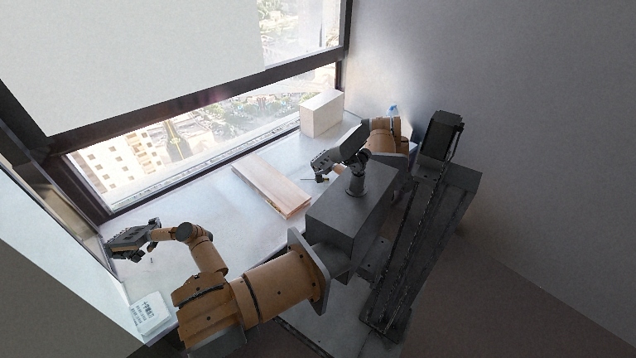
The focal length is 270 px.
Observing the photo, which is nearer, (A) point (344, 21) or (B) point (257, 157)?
(B) point (257, 157)

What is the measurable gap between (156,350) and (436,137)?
49.65 inches

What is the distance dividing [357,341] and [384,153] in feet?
2.582

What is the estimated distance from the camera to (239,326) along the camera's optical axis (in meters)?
0.624

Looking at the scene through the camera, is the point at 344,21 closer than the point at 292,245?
No

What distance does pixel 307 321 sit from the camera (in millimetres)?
1171

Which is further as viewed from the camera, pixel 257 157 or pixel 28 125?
pixel 257 157

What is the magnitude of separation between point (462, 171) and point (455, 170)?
15 millimetres

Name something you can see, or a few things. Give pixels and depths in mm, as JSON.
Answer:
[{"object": "large white box", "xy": [315, 117], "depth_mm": 1821}, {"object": "light wooden board", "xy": [263, 181], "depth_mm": 1509}, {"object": "white printed box", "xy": [146, 312], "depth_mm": 1015}]

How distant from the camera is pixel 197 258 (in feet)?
3.186

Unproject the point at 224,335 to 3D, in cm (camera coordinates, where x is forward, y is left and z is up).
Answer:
(57.9, 20.3, -34.0)

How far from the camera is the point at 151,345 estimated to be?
3.327ft

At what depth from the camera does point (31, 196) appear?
76.8cm

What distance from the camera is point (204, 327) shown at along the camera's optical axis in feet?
1.866

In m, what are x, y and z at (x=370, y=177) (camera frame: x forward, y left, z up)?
(0.873, -0.173, 0.004)

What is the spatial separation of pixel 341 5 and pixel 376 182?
1.448 metres

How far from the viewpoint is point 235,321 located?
2.027 feet

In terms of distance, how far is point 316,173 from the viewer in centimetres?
141.2
